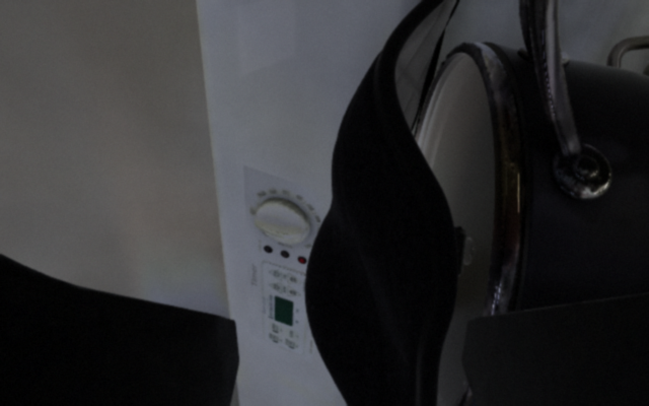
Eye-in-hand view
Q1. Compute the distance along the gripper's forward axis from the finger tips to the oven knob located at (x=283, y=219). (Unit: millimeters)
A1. 290 millimeters

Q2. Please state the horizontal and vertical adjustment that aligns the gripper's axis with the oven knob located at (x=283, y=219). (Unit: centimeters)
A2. left 4.1 centimeters / down 12.5 centimeters

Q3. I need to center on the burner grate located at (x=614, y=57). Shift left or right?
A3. right

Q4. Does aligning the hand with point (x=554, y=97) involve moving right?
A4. yes

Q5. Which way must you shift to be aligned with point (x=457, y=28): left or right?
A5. right

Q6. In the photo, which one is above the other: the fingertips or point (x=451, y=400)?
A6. the fingertips

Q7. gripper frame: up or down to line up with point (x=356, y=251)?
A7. down

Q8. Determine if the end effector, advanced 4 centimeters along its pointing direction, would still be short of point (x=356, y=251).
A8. yes

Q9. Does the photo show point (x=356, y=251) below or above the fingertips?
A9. above

